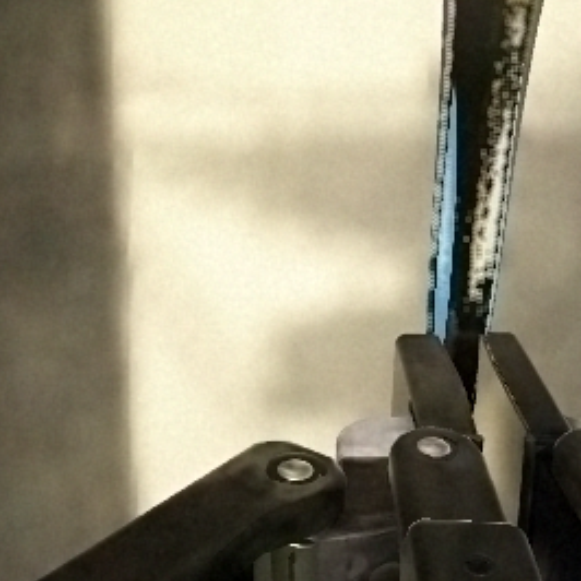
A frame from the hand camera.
Pixel (219, 271) is at a depth of 338 millimeters.
In camera coordinates, pixel (551, 143) has a depth of 313 millimeters.
Looking through the camera, pixel (276, 261) is about 335 millimeters away.
As far as I can tell, pixel (385, 313) is 338 millimeters from the camera.
In camera coordinates, pixel (503, 280) has a depth of 330 millimeters.
